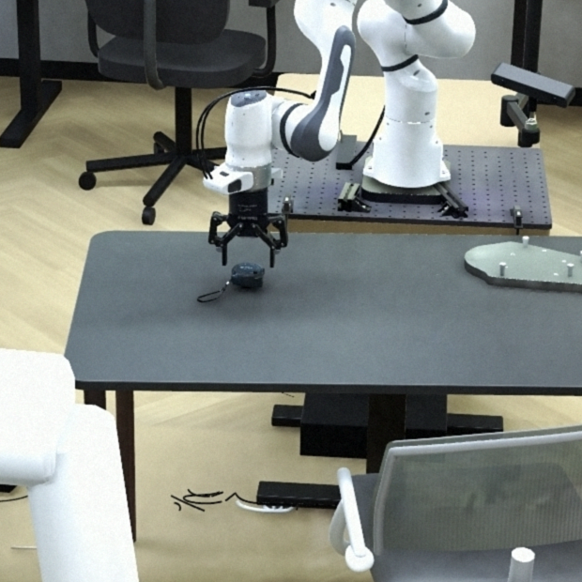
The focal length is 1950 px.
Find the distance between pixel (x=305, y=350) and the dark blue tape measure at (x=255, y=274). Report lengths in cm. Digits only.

29

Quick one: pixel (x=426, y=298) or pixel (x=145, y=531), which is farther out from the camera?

pixel (x=145, y=531)

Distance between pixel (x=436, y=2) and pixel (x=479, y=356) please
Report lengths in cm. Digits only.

84

